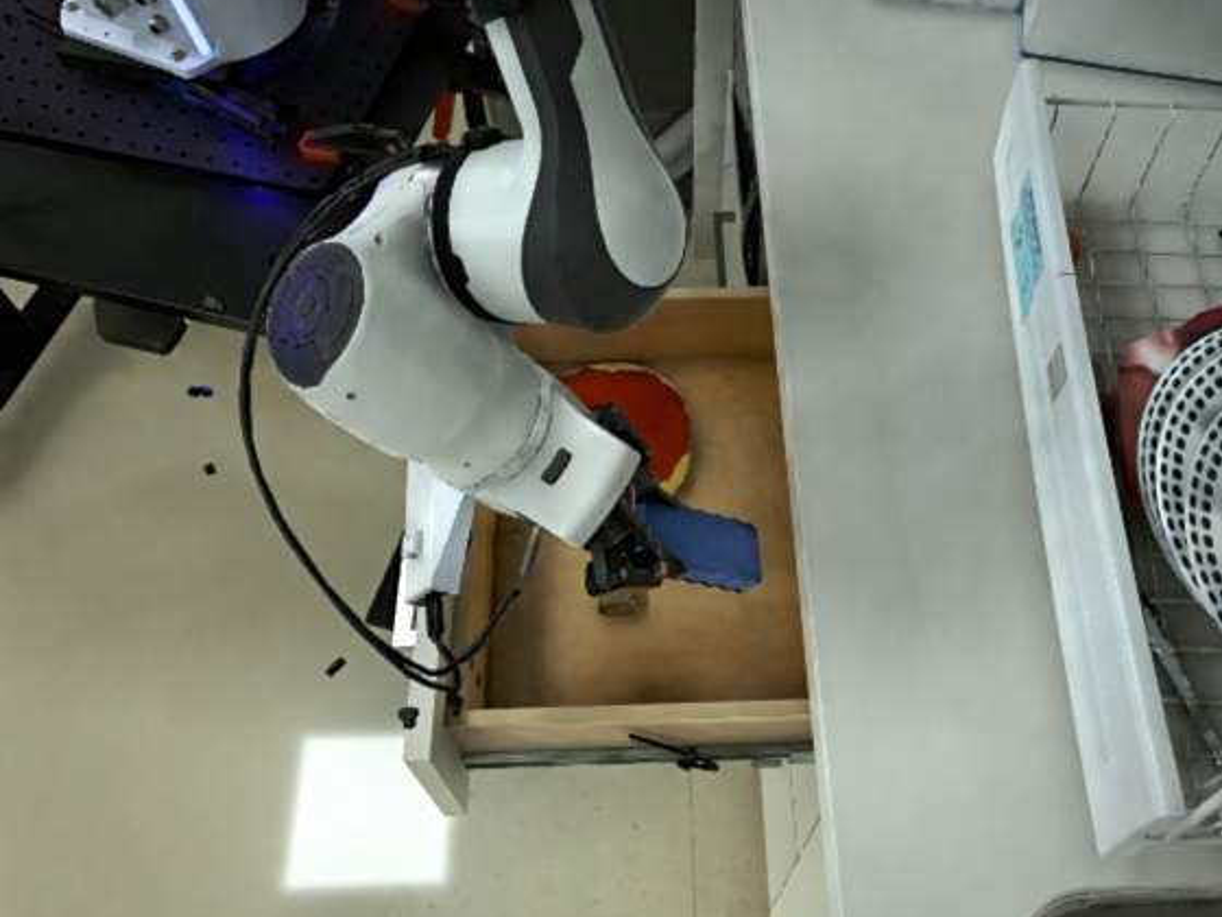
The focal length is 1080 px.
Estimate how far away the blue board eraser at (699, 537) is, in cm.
82.8
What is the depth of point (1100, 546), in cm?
61.0
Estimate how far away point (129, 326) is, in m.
0.919
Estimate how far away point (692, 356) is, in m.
1.035
